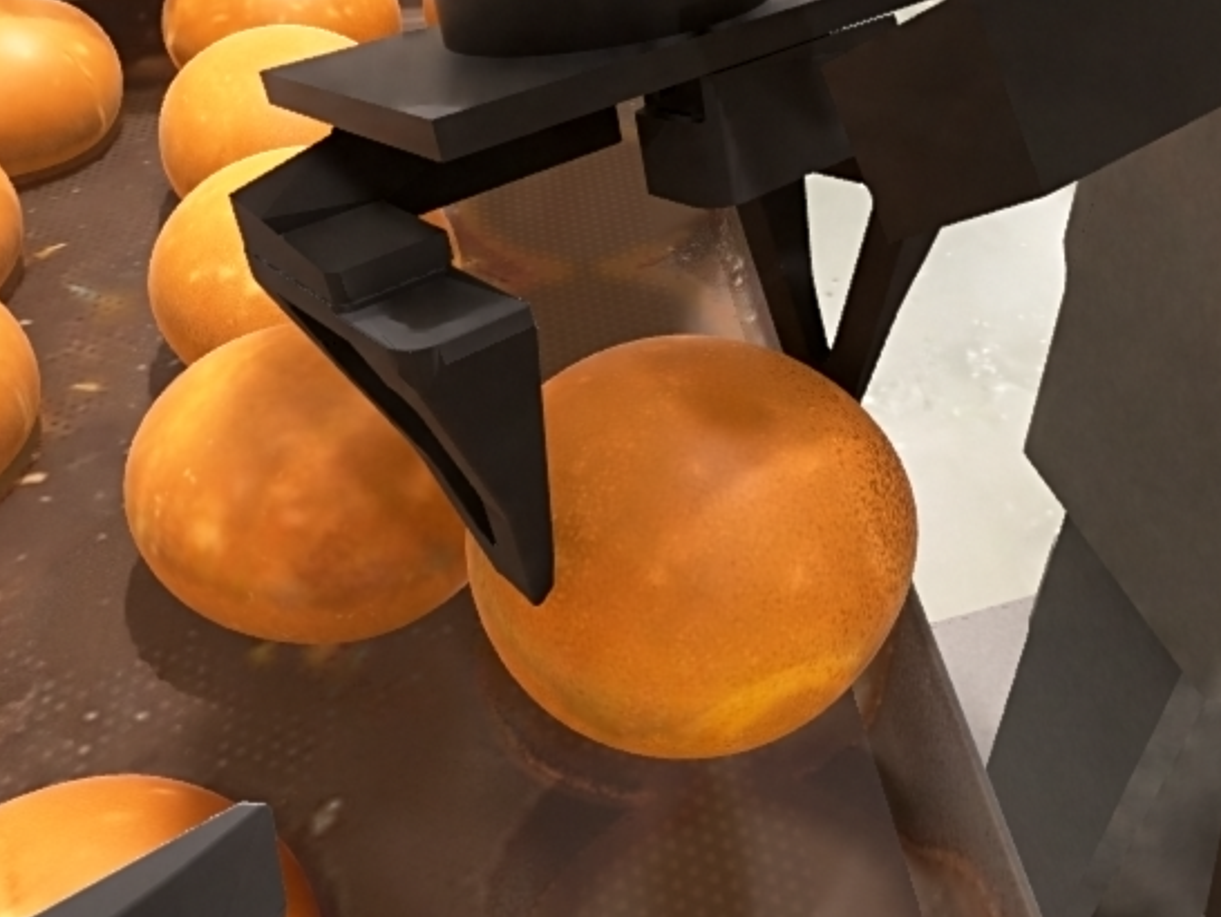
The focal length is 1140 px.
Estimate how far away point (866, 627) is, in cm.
22.2
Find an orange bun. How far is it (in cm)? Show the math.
Position in the image: (698, 448)
Edges: (592, 740), (794, 360)
Apparent size = √((794 − 592)² + (740 − 360)²) = 430 px
Actual size ≈ 8.7 cm
Distance = focal length × actual size ÷ apparent size = 1140 × 8.7 ÷ 430 = 23.1 cm
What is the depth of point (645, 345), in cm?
24.8
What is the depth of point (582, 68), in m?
0.162
